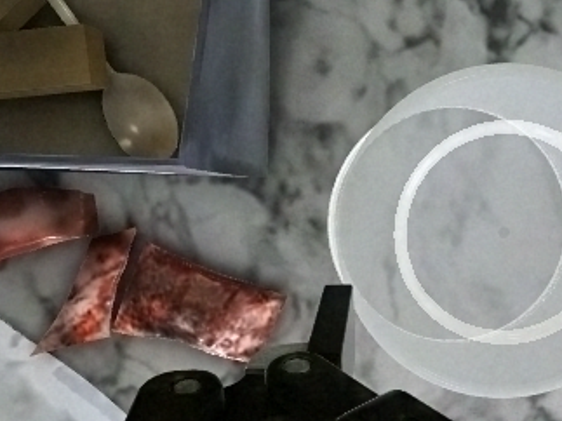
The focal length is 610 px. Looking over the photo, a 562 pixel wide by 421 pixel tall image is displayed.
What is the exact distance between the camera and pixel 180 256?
0.305 metres

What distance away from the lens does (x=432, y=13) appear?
0.285m

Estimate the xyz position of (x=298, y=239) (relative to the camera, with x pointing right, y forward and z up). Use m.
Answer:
(0.009, 0.296, -0.014)

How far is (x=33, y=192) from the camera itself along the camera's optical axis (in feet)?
1.003

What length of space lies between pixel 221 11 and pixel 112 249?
0.145 metres

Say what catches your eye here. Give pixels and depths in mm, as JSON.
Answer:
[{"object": "red wrapper", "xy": [220, 315], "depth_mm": 289}, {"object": "spoon", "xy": [147, 113], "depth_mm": 301}]

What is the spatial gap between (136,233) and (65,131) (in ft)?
0.186

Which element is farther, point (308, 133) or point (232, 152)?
point (308, 133)

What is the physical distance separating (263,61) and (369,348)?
141mm

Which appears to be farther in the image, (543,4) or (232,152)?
(543,4)

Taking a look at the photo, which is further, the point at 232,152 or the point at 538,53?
the point at 538,53

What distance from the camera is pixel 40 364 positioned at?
0.314 meters

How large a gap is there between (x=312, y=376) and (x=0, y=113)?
0.844ft

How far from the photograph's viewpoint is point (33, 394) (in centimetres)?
31.4

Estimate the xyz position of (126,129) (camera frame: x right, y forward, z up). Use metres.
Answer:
(-0.069, 0.300, 0.036)

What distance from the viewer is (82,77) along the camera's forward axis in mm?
285

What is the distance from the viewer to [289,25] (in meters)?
0.296

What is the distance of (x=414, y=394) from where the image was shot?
0.287 m
